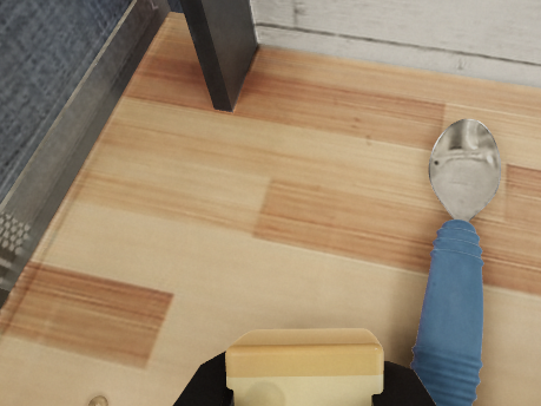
I need the distance between the fingertips and the spoon seen at (x=448, y=360). I need it in centimeters. -> Approx. 5.1 centimetres.
